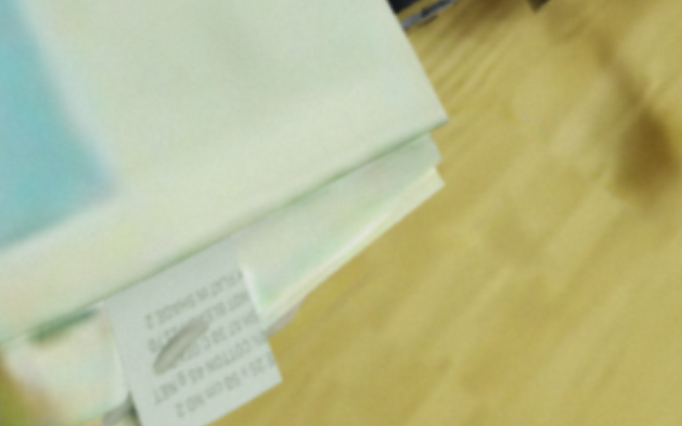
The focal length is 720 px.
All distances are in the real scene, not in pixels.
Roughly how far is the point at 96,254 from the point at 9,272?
0.015 metres

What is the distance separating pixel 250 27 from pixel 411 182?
49 mm

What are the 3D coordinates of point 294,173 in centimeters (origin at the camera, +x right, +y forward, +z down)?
(-1.0, 14.4, -0.8)

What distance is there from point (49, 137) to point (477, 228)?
0.185 metres

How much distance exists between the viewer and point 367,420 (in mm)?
231

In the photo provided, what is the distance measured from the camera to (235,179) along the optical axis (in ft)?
0.450

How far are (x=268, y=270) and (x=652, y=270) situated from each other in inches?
8.77

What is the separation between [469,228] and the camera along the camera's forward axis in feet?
0.897

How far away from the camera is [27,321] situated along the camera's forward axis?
113 mm

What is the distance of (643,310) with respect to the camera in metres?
0.308

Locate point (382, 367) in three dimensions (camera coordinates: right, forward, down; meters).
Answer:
(0.012, 0.239, 0.050)

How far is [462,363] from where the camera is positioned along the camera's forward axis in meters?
0.256

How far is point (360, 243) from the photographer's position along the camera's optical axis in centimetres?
15.6

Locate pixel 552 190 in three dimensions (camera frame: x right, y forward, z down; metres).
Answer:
(0.080, 0.300, -0.009)

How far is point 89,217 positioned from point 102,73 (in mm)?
28

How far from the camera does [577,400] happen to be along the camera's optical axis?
0.913ft

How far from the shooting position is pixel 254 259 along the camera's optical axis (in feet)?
0.459

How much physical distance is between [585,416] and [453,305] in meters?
0.065
